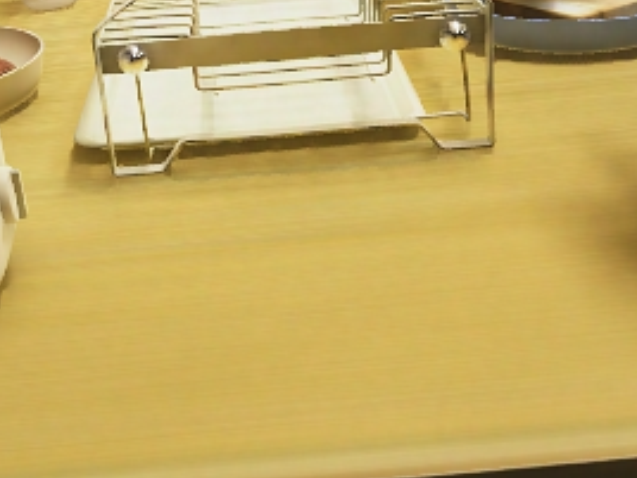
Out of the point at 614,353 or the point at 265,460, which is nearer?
the point at 265,460

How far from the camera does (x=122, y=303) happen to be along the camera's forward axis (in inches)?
21.21

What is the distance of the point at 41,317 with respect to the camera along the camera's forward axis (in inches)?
20.86

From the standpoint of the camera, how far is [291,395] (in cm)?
46.0

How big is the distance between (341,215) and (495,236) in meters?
0.090

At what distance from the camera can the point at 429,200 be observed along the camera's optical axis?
630 mm

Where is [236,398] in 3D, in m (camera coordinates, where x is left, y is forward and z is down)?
(0.035, 0.460, 0.068)

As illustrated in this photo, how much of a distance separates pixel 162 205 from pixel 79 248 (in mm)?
67

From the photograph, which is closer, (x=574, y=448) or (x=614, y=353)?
(x=574, y=448)

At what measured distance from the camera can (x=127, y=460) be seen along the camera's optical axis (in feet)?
1.396

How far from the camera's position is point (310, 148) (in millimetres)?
714

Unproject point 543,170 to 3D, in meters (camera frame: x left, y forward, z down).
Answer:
(-0.136, 0.662, -0.042)

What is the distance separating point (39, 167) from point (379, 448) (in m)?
0.377

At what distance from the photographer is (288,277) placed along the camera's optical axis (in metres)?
0.555

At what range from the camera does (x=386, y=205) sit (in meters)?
0.627

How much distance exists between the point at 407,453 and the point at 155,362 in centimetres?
13.0

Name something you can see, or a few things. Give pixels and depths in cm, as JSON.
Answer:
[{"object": "white dish rack", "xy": [376, 32], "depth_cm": 67.1}]
